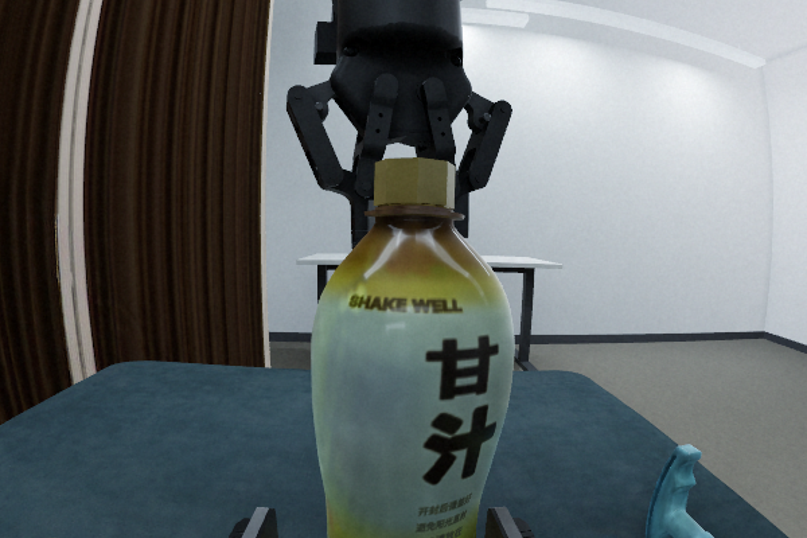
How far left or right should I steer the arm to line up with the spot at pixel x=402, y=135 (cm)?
1.2 cm to the right.
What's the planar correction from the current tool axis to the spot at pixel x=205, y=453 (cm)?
15.6 cm to the left, 5.7 cm down.
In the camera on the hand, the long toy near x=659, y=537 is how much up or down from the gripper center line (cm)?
5.5 cm down.
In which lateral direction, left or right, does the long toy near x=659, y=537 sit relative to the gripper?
Right.
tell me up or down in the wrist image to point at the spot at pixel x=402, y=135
Up.
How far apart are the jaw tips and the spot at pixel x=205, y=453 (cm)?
25.1 cm.
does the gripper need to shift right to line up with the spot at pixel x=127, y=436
No.
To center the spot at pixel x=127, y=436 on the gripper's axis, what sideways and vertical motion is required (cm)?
24.8 cm to the left, 5.5 cm down.
